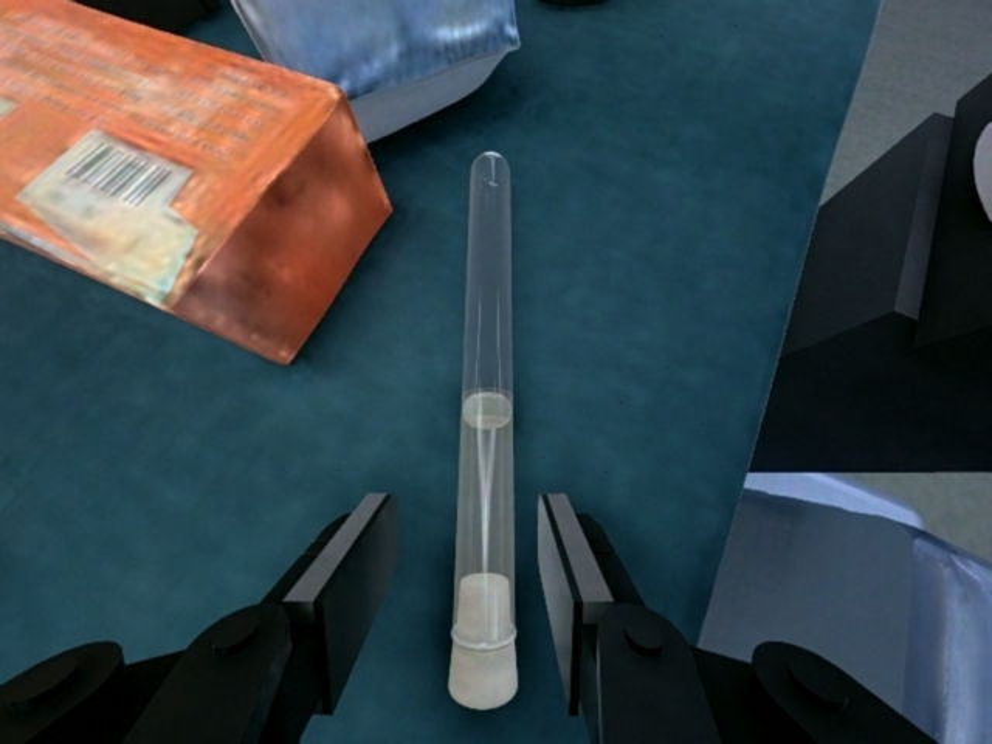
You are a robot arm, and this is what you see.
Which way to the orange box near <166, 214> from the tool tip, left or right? Left.
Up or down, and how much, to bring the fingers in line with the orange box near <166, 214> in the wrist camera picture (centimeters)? Up 8.6 cm.
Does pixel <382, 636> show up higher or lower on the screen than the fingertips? Lower.
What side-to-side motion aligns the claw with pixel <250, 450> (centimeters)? Left 8.6 cm.
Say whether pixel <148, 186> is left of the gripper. Yes.
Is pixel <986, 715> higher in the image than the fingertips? No.
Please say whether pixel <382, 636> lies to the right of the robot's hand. No.
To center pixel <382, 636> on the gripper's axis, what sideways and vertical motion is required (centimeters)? Left 2.9 cm and down 4.5 cm.
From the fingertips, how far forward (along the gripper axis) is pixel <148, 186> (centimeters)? 2.2 cm.
